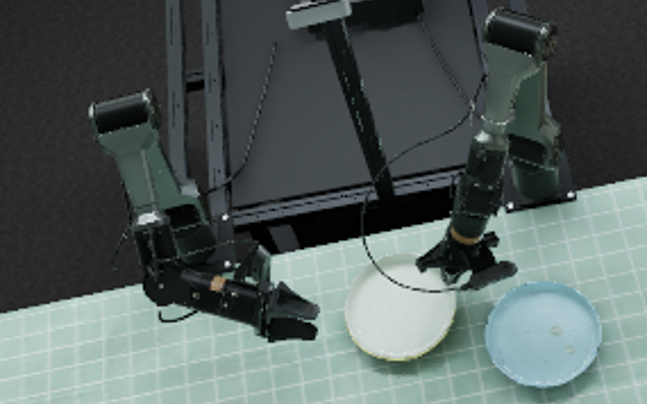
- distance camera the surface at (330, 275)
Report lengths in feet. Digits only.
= 7.6
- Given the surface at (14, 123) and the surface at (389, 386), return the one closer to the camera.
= surface at (389, 386)
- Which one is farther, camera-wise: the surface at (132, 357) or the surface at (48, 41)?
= surface at (48, 41)
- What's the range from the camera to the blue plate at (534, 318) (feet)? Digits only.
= 7.2
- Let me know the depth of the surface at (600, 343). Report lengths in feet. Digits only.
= 7.1
